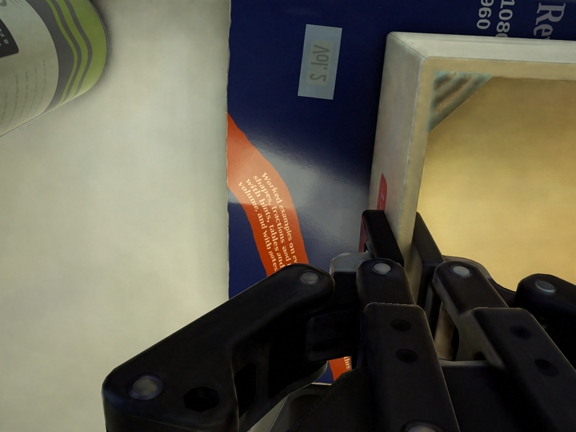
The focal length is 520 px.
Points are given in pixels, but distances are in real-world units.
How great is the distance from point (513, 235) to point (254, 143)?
0.110 meters

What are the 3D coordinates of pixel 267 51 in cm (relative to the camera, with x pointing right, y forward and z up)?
(-0.7, 18.8, 5.9)

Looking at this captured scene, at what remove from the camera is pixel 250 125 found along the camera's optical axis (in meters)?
0.199

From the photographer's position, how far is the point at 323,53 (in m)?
0.187

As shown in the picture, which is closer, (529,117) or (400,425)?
(400,425)

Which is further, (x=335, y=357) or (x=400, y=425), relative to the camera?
(x=335, y=357)

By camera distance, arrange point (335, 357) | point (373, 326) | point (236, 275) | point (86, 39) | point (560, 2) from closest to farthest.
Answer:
point (373, 326), point (335, 357), point (560, 2), point (86, 39), point (236, 275)

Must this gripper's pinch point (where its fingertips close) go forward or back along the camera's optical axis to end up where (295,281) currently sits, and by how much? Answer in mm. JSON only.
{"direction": "back", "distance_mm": 53}

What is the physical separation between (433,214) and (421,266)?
0.076m

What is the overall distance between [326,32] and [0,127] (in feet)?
0.361

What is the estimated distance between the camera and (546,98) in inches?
7.39

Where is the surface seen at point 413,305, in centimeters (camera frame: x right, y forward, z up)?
(2.5, 10.5, -1.8)

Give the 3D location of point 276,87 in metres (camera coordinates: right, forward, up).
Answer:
(-0.004, 0.193, 0.047)

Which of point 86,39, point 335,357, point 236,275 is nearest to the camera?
point 335,357

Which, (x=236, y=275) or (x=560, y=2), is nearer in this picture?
(x=560, y=2)

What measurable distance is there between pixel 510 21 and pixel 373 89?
0.052 meters

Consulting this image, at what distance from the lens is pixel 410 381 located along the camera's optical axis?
0.085m

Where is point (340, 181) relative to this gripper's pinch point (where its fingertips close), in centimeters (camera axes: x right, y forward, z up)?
(-1.2, 3.3, 2.0)

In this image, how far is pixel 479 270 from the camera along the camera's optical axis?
0.422 ft

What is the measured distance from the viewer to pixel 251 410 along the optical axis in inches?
4.37

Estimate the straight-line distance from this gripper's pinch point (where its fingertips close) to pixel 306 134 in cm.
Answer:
5.2

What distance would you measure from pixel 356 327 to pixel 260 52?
109 mm

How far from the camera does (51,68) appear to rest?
6.87 inches

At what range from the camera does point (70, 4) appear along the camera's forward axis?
0.199 meters

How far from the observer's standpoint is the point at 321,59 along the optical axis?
0.188m

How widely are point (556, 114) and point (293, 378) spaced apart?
0.456 ft

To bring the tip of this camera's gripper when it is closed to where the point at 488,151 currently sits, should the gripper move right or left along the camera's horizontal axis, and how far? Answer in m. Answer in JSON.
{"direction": "right", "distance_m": 0.042}
